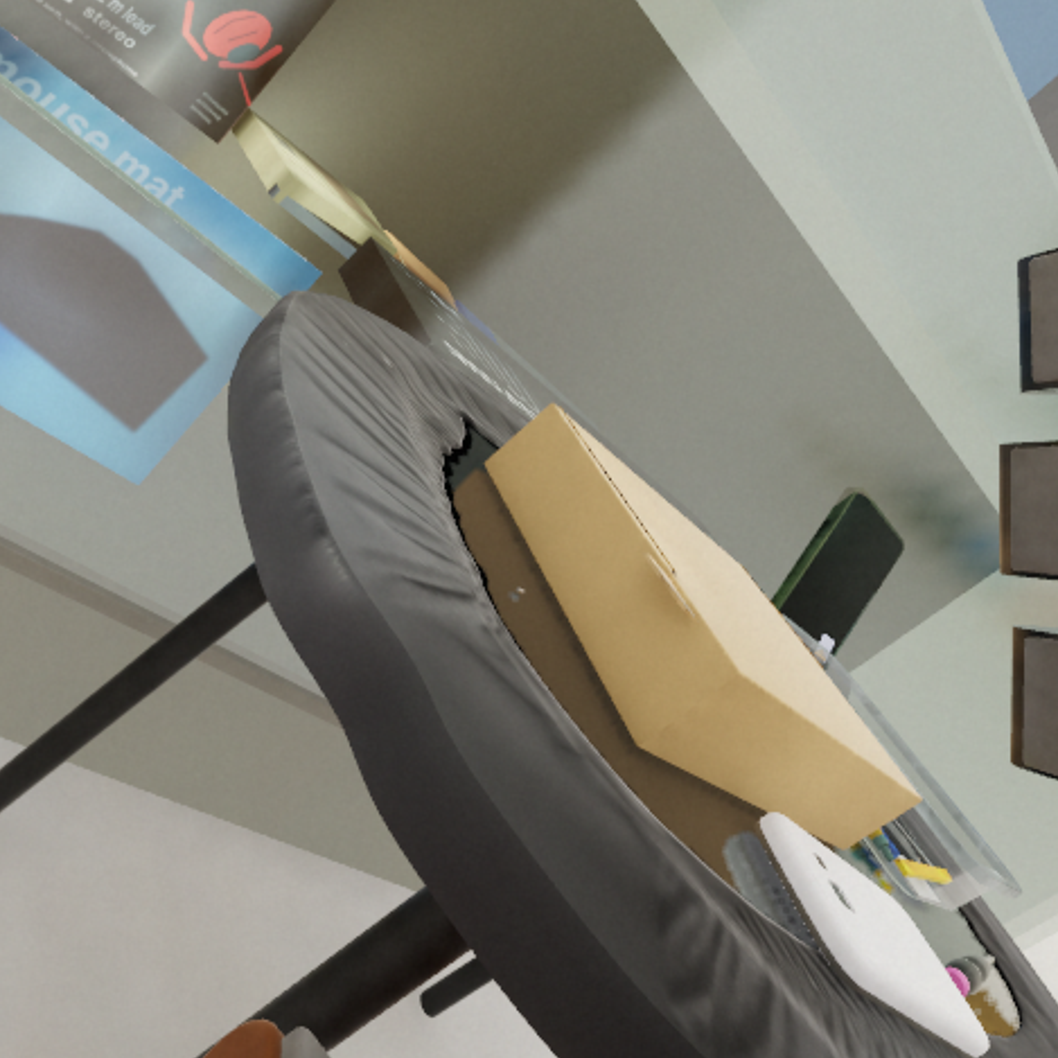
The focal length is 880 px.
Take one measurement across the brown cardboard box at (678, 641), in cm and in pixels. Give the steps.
Real span ≈ 24.4 cm
Endpoints: (516, 435), (843, 850)
Span in pixels = √((843 − 516)² + (850 − 435)²) = 528 px
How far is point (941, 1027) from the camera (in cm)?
31.6
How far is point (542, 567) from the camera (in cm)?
36.8
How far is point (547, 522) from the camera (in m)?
0.377
